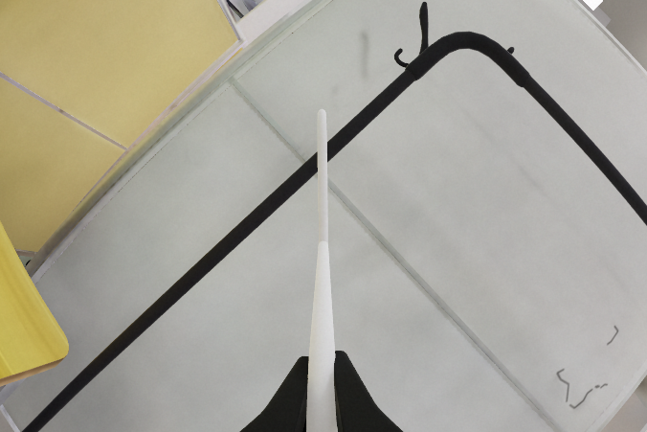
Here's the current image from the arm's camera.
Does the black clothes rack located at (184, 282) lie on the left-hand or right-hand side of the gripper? left
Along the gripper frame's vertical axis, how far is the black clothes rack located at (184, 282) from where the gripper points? down: 17.7 centimetres
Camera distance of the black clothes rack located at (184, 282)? 45.8 centimetres
